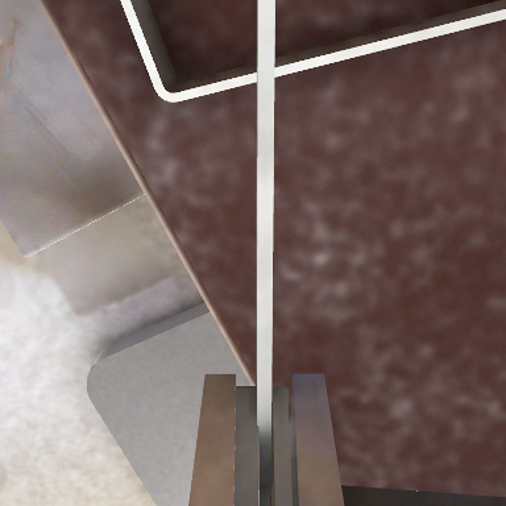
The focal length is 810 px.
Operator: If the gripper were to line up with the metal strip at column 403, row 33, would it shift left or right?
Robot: Right
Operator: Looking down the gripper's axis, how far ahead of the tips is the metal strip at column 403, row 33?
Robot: 0.081 meters
